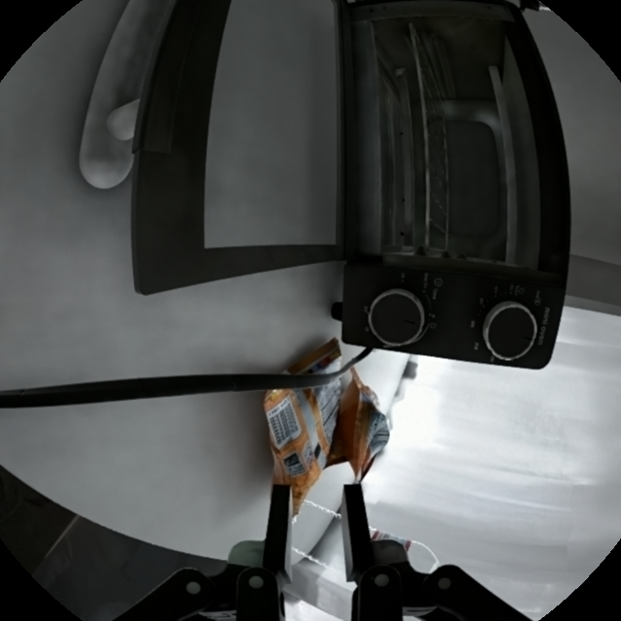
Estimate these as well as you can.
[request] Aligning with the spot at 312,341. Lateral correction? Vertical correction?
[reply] 0.1 centimetres left; 1.3 centimetres up
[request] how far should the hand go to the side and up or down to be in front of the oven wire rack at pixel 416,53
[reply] 9.2 centimetres right; 28.2 centimetres up
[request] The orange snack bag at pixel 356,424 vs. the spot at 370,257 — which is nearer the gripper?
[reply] the orange snack bag at pixel 356,424
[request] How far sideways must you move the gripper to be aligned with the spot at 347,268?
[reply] 2.8 centimetres right
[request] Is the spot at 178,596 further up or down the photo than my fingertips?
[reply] down
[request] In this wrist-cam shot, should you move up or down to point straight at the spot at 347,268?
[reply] up
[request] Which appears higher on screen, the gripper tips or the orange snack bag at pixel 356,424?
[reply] the orange snack bag at pixel 356,424
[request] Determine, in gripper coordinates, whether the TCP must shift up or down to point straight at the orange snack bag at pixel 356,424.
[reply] down
